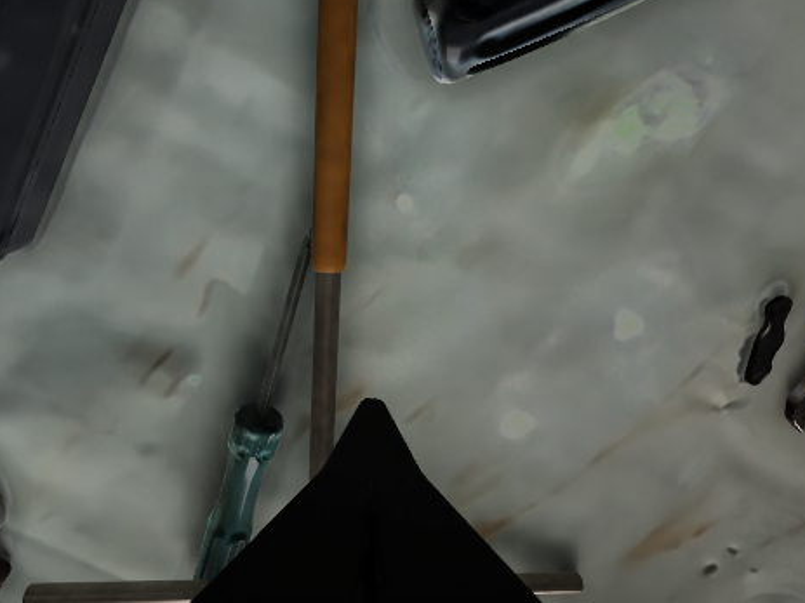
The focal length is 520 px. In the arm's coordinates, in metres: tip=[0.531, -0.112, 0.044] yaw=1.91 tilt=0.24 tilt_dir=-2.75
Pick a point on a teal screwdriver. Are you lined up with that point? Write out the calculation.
Teal screwdriver: at (228, 522)
Going straight down, the gripper lands at: (375, 327)
Error right in the image ≈ -0.049 m
Error up in the image ≈ -0.067 m
Image right, in the arm's axes = (cos(yaw), sin(yaw)) = (cos(1.91), sin(1.91)) = (-0.333, 0.943)
Image up, in the arm's axes = (-sin(yaw), cos(yaw)) = (-0.943, -0.333)
Move = error right * image right + error up * image up = -0.049 * (-0.333, 0.943) + (-0.067) * (-0.943, -0.333) = (0.079, -0.024) m
Goal = tip + move = (0.531, -0.112) + (0.079, -0.024) = (0.610, -0.136) m
Distance to move = sqrt(0.079^2 + (-0.024)^2) = 0.083 m
Lined up (within 0.02 m)? 0.083 >= 0.02, so no
